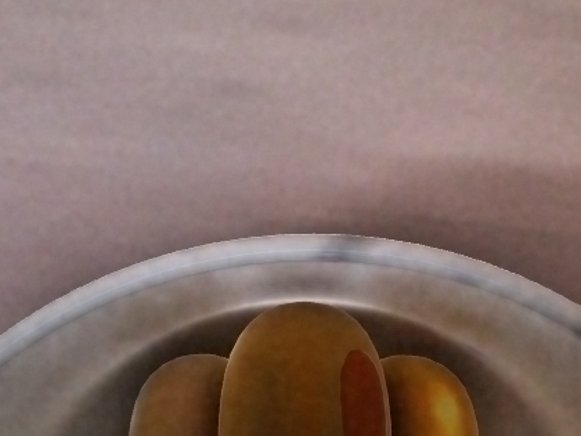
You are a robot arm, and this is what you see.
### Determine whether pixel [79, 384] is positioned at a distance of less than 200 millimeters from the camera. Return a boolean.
true

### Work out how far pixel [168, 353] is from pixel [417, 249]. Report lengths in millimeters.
52

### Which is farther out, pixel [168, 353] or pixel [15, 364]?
pixel [168, 353]

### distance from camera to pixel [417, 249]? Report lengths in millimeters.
72

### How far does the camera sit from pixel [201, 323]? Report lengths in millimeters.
106

